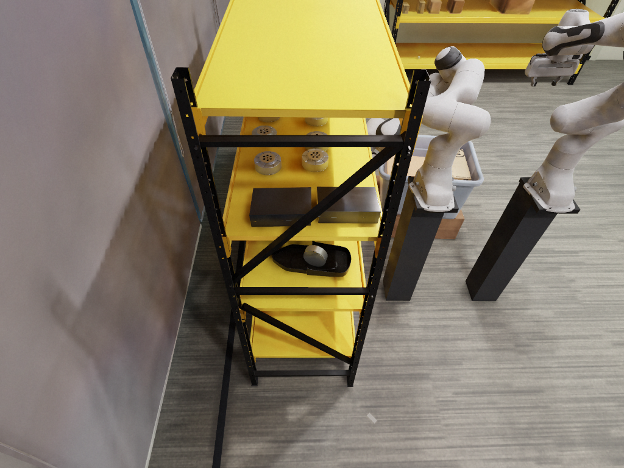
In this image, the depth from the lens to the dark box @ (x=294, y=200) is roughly 115 cm.
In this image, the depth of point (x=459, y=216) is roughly 240 cm.
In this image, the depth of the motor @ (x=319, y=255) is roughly 150 cm.
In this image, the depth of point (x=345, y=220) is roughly 115 cm.
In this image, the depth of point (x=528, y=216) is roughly 169 cm.
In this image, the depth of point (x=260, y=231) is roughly 113 cm.
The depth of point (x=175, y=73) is 74 cm.
